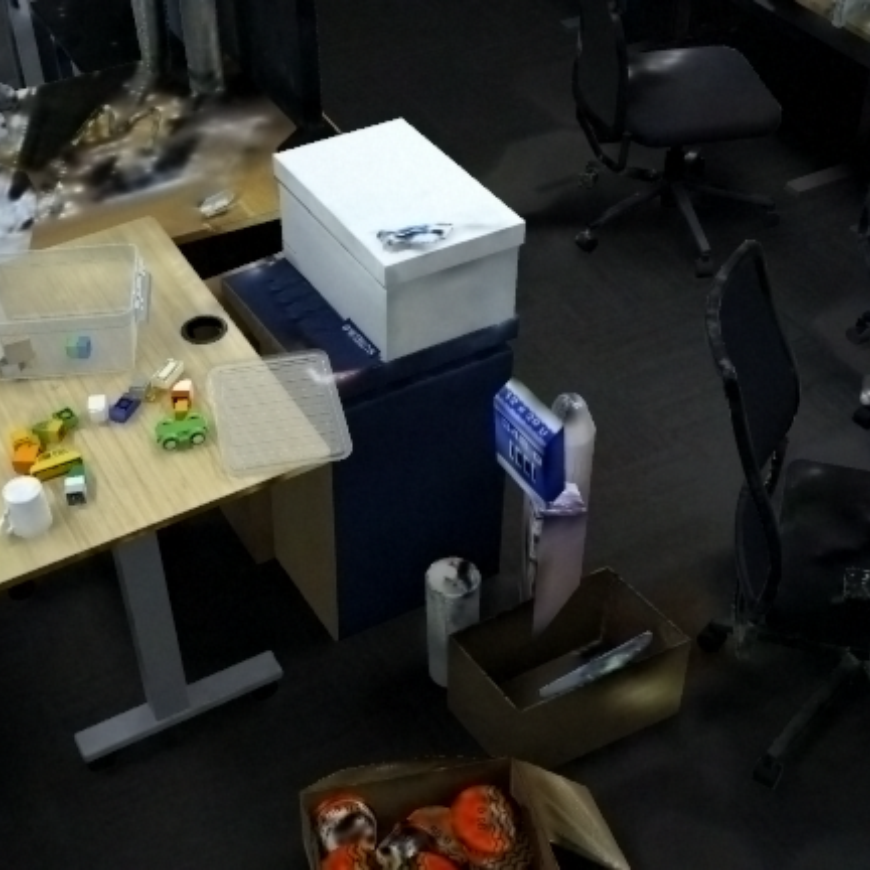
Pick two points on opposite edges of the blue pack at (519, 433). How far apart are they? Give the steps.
Real span ≈ 20.6 cm
Endpoints: (493, 407), (565, 479)
Span in the image = √((565 - 493)² + (479 - 407)²) = 102 px
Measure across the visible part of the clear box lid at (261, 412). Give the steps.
Real span ≈ 23.6 cm
Endpoints: (215, 420), (340, 401)
Span in the image = √((340 - 215)² + (420 - 401)²) = 126 px
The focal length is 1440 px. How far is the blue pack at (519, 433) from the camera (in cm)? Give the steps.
Depth = focal length × real span / span in the image = 1440 × 20.6 / 102 = 290.8 cm
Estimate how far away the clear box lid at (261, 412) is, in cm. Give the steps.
Depth = focal length × real span / span in the image = 1440 × 23.6 / 126 = 269.7 cm
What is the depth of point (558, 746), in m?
3.066
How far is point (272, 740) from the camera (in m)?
3.190
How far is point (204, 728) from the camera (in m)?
3.221
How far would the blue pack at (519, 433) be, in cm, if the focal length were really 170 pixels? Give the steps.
Depth = focal length × real span / span in the image = 170 × 20.6 / 102 = 34.3 cm
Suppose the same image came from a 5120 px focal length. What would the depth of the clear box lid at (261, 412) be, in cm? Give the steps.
Depth = focal length × real span / span in the image = 5120 × 23.6 / 126 = 959.0 cm
